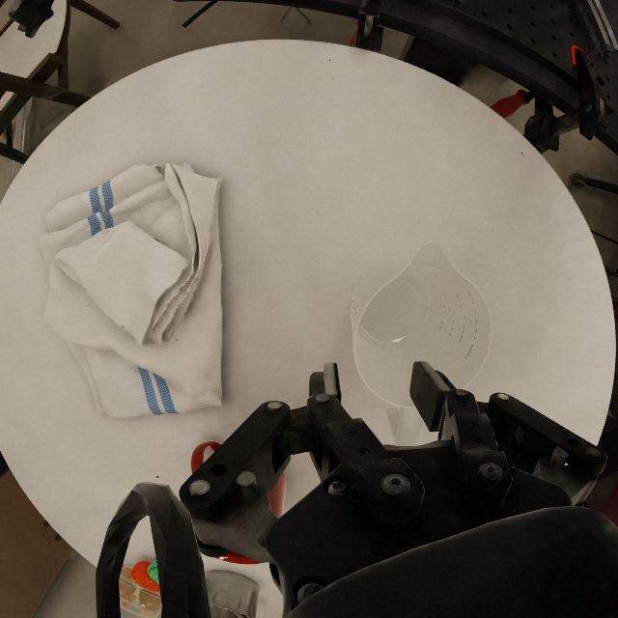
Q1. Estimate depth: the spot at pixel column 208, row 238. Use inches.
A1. Around 8.3 inches

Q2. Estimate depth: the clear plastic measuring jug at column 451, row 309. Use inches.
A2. Around 8.3 inches

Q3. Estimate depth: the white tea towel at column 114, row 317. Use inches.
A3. Around 8.6 inches

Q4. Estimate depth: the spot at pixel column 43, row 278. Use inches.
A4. Around 9.7 inches

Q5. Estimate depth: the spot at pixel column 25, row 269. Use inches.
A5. Around 9.7 inches

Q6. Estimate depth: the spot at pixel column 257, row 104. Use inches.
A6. Around 8.3 inches

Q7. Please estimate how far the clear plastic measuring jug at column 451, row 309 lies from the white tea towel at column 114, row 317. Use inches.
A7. Around 9.9 inches

